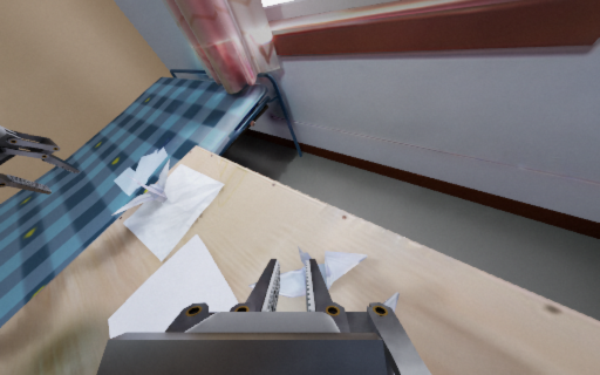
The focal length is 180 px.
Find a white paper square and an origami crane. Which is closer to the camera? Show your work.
White paper square: at (186, 186), depth: about 48.9 cm
Origami crane: at (338, 260), depth: about 23.2 cm
Comparison: 23.2 < 48.9
Closer to the camera: origami crane
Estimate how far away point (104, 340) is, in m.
0.32
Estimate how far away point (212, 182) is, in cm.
47.1
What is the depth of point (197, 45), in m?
0.77
